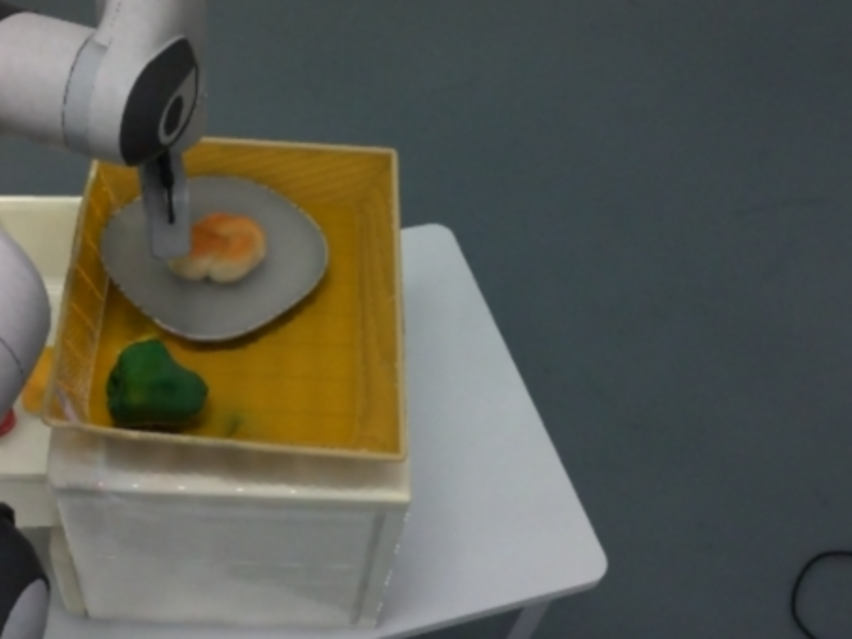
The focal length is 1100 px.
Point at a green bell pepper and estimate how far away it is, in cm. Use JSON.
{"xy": [177, 391], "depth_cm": 101.0}
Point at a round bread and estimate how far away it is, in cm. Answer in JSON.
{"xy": [215, 241], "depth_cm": 114.0}
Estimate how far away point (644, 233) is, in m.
2.73
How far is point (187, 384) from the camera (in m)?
1.02
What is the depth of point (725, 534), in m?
2.25
